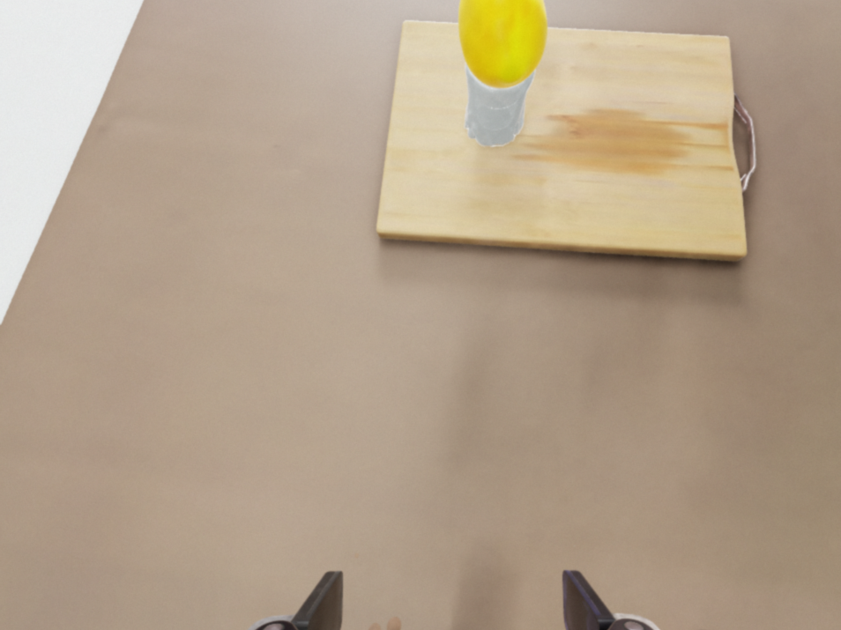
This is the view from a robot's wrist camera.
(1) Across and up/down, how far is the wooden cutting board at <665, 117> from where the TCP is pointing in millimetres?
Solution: The sideways and vertical offset from the gripper's axis to the wooden cutting board at <665, 117> is 203 mm right and 348 mm up.
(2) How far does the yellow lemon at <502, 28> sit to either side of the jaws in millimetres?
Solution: The lateral shift required before the jaws line up with the yellow lemon at <502, 28> is 34 mm right.
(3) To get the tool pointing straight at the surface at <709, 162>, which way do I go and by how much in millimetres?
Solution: Centering the claw on the surface at <709, 162> means moving it 239 mm right and 299 mm up.
